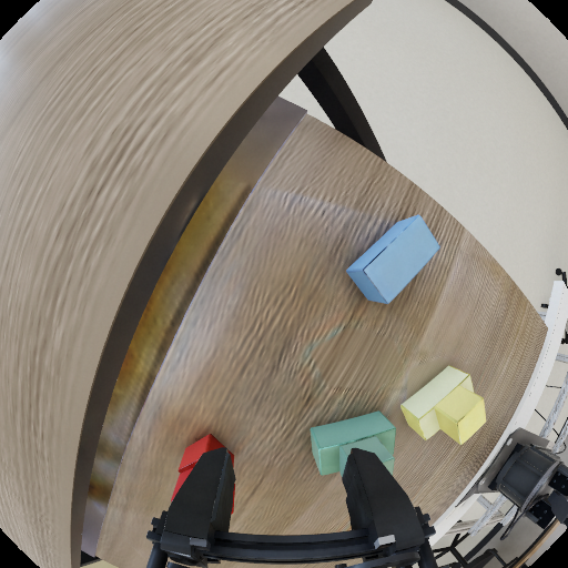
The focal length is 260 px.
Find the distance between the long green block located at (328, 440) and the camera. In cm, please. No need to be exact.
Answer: 16
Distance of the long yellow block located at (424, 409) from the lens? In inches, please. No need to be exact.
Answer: 7
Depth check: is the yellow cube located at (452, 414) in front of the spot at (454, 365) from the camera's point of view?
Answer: yes
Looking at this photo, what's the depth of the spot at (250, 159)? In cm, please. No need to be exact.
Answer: 16
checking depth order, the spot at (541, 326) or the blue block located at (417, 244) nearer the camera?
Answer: blue block located at (417, 244)
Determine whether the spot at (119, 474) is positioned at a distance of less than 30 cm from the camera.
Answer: yes
